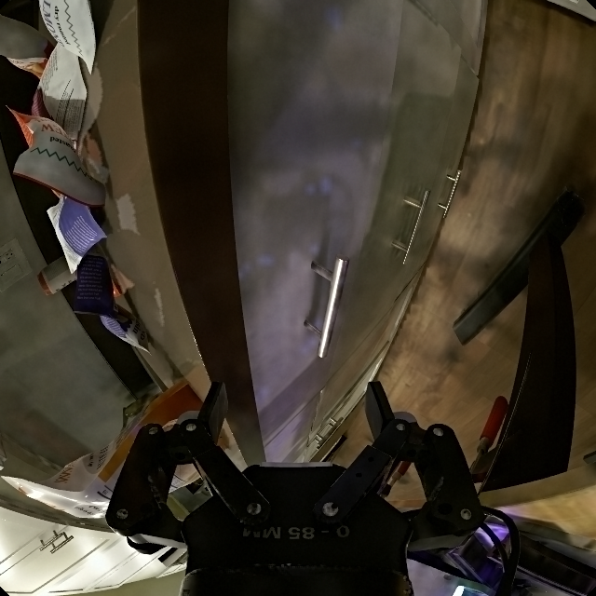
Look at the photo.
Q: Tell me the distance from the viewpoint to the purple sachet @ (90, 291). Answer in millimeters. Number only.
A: 235
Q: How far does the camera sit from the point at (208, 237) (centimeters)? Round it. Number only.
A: 13
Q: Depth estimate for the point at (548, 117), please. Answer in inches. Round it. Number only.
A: 18
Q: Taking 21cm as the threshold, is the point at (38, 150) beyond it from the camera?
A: No
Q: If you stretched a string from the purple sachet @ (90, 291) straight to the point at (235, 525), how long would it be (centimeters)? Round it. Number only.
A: 26
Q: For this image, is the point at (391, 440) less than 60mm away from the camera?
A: No
